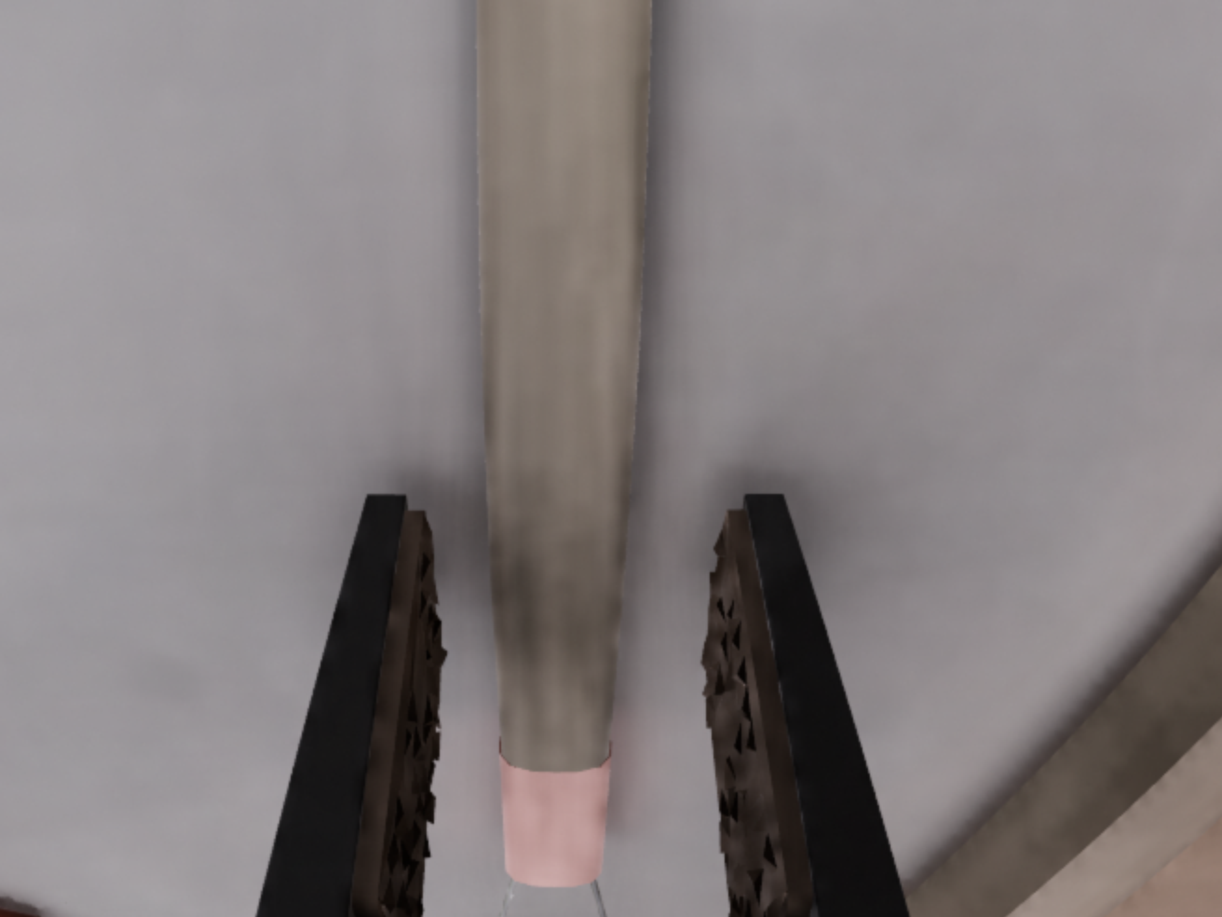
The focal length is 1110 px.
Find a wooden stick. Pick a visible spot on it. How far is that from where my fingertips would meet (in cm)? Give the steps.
Where the fingertips would meet: at (574, 589), depth ~ 11.9 cm
Wooden stick: at (572, 465), depth ~ 10.7 cm
Forward = object depth - fingertip depth = 10.7 - 11.9 = -1.2 cm
Right of the fingertips ~ 0.0 cm
Down from the fingertips ~ -1.5 cm
Distance = sqrt(forward**2 + right**2 + down**2) = sqrt((-1.2)**2 + 0.0**2 + (-1.5)**2) = 1.9 cm
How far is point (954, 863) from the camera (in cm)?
16.3
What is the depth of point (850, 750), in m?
0.086
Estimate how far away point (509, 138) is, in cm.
8.7
